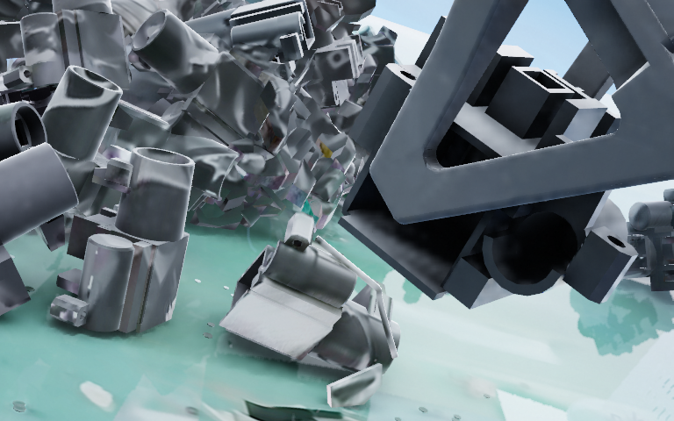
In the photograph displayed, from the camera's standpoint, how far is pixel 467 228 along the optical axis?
293 millimetres

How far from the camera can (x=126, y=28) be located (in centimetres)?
66.1

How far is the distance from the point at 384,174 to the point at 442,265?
0.091ft

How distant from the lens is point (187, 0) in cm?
68.7

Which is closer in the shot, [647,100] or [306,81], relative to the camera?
[647,100]

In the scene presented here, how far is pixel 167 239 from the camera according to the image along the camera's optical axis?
18.67 inches

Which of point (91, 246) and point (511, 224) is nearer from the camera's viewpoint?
point (511, 224)

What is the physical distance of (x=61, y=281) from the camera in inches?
18.42

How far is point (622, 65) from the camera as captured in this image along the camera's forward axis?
0.713ft

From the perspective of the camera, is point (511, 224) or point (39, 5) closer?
point (511, 224)

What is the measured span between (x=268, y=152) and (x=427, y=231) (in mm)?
339

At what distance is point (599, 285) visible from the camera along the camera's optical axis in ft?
0.794

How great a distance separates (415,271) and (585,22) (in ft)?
0.224

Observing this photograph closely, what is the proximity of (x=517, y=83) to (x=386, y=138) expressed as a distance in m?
0.034

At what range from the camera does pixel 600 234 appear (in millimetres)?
242

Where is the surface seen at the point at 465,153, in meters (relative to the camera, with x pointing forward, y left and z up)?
(0.293, -0.031, 0.014)

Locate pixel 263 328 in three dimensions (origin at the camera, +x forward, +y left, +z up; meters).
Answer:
(0.490, 0.030, -0.048)

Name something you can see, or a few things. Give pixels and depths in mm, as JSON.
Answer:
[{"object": "grey moulding", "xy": [120, 284], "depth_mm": 460}]
